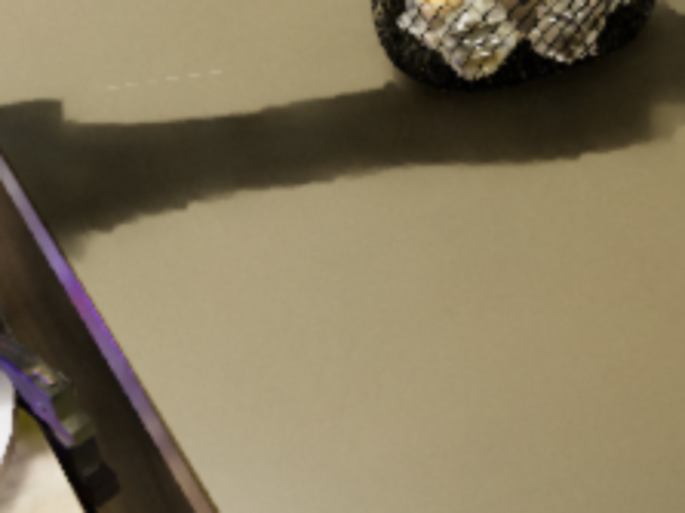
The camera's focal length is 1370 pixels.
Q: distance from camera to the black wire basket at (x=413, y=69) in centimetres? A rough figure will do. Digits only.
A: 76
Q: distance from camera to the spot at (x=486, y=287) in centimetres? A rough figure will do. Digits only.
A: 64
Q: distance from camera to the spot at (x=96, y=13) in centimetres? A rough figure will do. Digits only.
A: 83
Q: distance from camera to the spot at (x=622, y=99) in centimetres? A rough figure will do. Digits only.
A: 73
